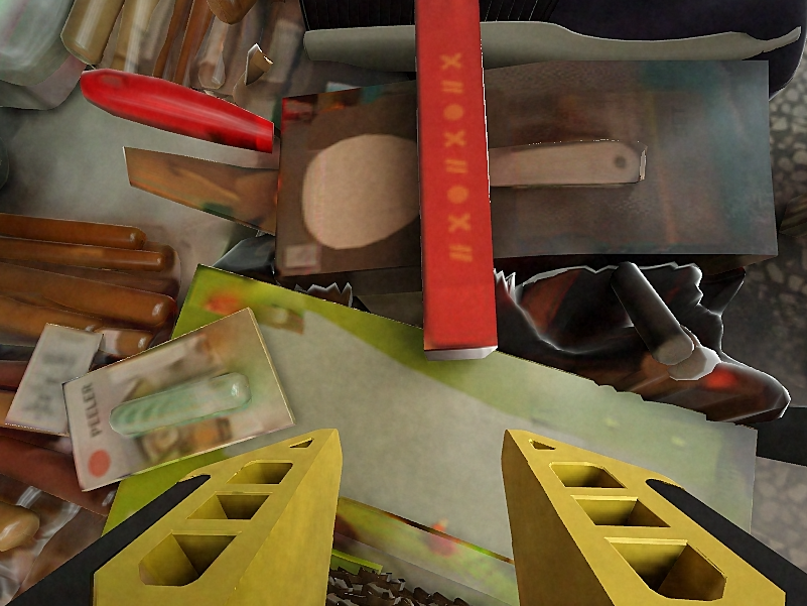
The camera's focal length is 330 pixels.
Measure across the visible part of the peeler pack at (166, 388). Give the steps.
Actual size ≈ 7.0 cm
Endpoints: (153, 346), (188, 457)
Size in the image = sqrt((188 - 153)^2 + (457 - 346)^2) = 116 px
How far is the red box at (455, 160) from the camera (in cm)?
13.9
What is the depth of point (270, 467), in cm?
7.5
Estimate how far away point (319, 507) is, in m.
0.077
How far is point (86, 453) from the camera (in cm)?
19.6
